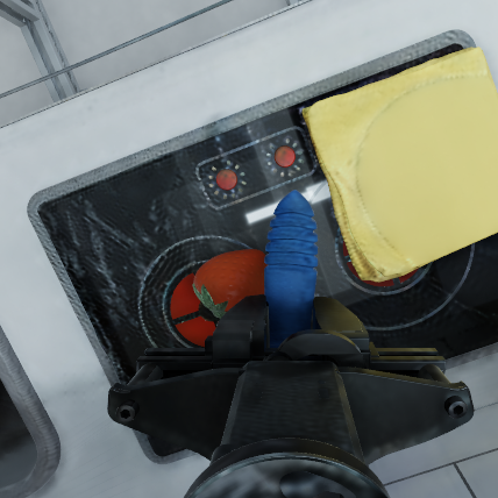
am i left of the yellow folded cloth seen at (397,158)
a. Yes
b. No
a.
How far is the yellow folded cloth seen at (397,158) beyond where the jaws currently end, along the gripper axis?
a. 59mm
b. 99mm
c. 35mm
a.
In its own camera frame, must the tool tip rise or drop to point straight at the yellow folded cloth seen at (397,158)?
a. up
b. down
a.
